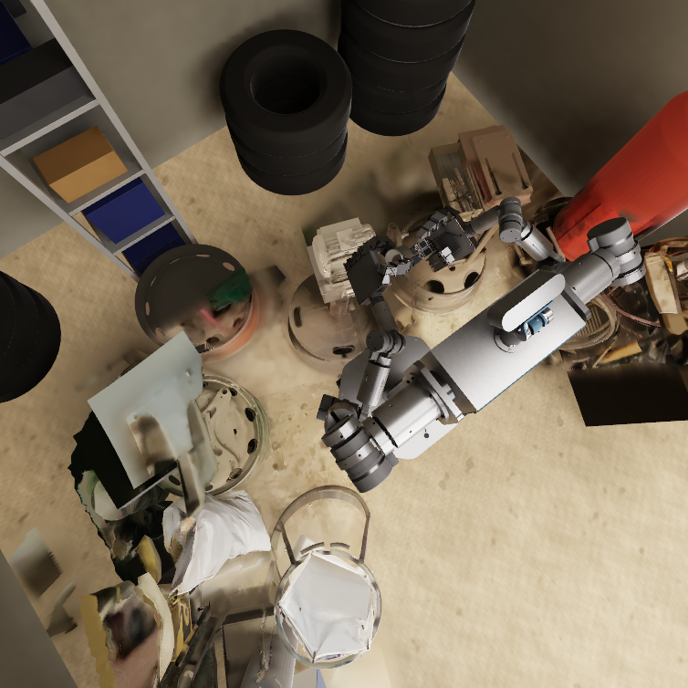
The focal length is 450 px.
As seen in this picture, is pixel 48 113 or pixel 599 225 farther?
pixel 48 113

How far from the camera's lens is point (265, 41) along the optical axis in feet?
8.38

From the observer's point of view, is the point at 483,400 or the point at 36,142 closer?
the point at 483,400

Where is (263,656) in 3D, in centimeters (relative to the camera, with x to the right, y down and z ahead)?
(-36.4, 140.9, 204.0)

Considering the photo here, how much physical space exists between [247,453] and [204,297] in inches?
35.27

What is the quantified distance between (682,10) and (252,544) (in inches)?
124.78

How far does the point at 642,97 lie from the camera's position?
2.30 m

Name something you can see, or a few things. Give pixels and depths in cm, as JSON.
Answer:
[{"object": "white sack", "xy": [194, 548], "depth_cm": 200.8}, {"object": "brown metal box", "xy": [501, 158], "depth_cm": 190.0}, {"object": "thin curved band", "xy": [339, 495], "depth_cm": 264.0}]

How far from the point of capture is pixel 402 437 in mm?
1000

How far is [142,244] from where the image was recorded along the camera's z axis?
263.5cm

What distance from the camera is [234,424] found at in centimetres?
238.1

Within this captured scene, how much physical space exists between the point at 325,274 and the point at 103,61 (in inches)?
68.38

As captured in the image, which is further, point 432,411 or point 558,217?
point 558,217

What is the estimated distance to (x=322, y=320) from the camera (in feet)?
8.28

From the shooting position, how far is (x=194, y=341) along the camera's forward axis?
251.3 cm

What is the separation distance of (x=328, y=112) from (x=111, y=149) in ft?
3.81

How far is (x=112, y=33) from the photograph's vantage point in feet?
7.09

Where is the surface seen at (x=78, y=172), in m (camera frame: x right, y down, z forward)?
(-1.086, -0.701, 1.848)
